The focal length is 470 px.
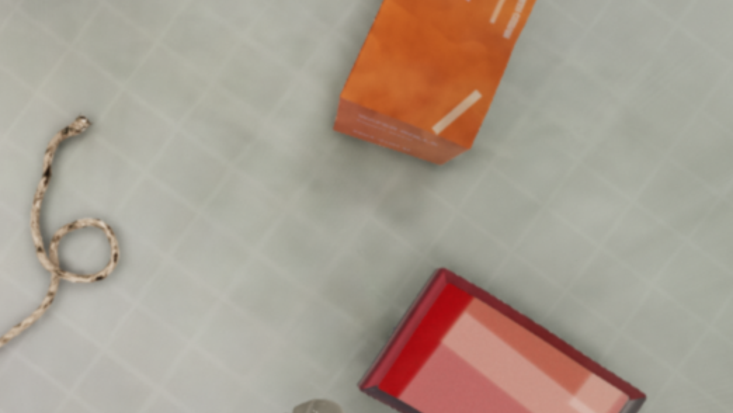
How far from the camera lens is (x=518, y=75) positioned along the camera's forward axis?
368mm

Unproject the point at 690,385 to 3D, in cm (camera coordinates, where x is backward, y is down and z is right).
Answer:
(-36.7, 12.6, 20.9)

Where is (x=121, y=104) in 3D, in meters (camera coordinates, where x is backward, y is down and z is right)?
(-0.304, -0.071, -0.174)

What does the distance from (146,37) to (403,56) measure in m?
0.17

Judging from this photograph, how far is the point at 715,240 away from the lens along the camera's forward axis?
0.38 meters

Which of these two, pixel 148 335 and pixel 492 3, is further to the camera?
pixel 492 3

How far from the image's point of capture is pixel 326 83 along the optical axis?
1.109ft

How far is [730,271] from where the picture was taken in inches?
15.08

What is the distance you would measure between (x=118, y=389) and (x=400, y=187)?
23.9 centimetres

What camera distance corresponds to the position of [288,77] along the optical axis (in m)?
0.33

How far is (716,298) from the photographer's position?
1.242 ft

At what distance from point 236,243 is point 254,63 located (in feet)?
0.41

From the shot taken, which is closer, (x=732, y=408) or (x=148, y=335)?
(x=148, y=335)

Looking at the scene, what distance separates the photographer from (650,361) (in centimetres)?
36.3

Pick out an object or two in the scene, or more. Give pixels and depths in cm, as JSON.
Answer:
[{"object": "orange cardboard box", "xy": [434, 100], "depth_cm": 30.1}]

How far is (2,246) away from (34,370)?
0.09m

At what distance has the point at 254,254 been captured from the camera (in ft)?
1.02
